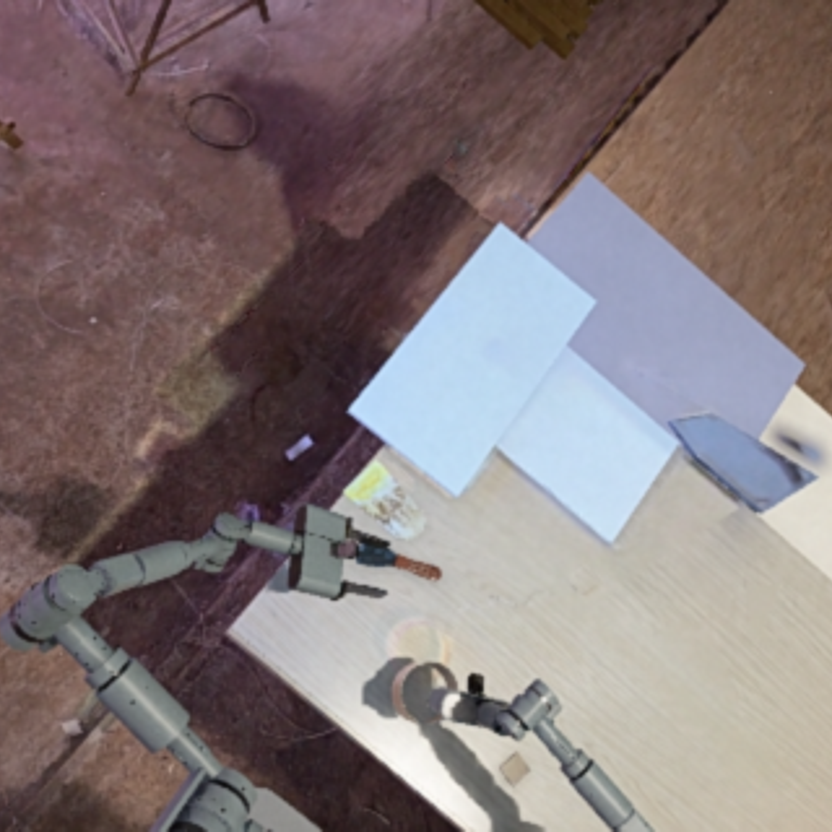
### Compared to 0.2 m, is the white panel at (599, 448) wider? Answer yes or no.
Yes

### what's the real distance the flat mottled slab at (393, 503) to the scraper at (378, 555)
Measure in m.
distance from the flat mottled slab at (393, 503) to the scraper at (378, 555) is roughly 0.11 m

